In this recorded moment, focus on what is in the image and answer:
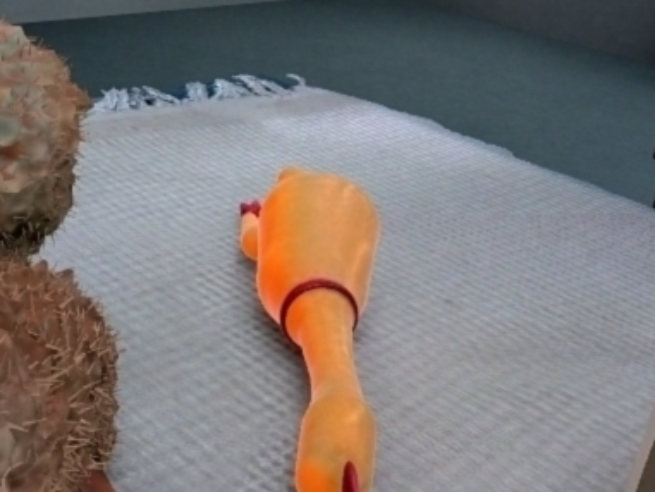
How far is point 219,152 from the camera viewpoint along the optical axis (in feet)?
2.59

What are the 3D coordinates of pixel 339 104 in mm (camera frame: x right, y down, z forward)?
(12, -138, 950)

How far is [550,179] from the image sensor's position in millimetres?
813

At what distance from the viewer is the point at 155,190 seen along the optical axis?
702mm

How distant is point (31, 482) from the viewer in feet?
0.76

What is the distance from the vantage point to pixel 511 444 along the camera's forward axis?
46.4cm

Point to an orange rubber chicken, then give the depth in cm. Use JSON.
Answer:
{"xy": [299, 291], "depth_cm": 49.8}

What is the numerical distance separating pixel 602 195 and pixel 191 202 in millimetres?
335

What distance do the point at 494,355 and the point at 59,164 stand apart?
27.2 cm

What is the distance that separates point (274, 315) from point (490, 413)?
4.88 inches

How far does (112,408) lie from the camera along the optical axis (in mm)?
372

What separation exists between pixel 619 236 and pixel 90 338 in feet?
1.57

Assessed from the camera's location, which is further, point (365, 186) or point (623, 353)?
point (365, 186)

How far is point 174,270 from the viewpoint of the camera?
0.59 metres

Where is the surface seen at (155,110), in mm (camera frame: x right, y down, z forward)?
(-153, -120, 869)

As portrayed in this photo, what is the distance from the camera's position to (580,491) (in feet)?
1.44
